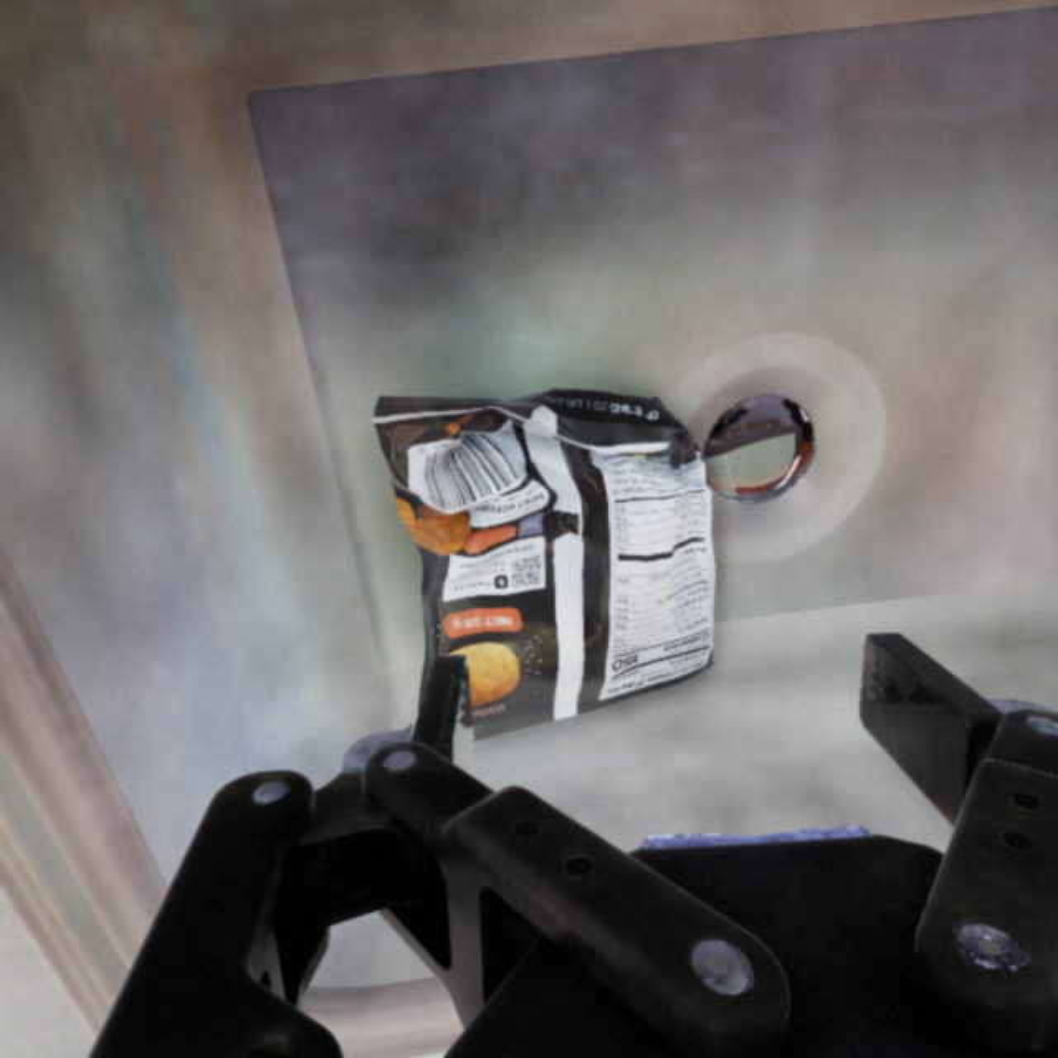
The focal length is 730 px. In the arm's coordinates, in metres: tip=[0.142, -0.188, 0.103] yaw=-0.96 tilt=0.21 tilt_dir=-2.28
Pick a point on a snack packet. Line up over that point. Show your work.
Snack packet: pixel (546, 571)
Going straight down, the gripper lands at: (594, 511)
Error right in the image ≈ -0.017 m
Error up in the image ≈ -0.021 m
Image right, in the arm's axes = (cos(yaw), sin(yaw)) = (cos(-0.96), sin(-0.96)) = (0.574, -0.819)
Image up, in the arm's axes = (-sin(yaw), cos(yaw)) = (0.819, 0.574)
Move = error right × image right + error up × image up = -0.017 × (0.574, -0.819) + (-0.021) × (0.819, 0.574) = (-0.027, 0.002) m
New position = tip + move = (0.142, -0.188) + (-0.027, 0.002) = (0.115, -0.186) m
Distance to move = √((-0.027)² + 0.002²) = 0.027 m
Lined up already (within 0.02 m)? 0.027 ≥ 0.02, so no
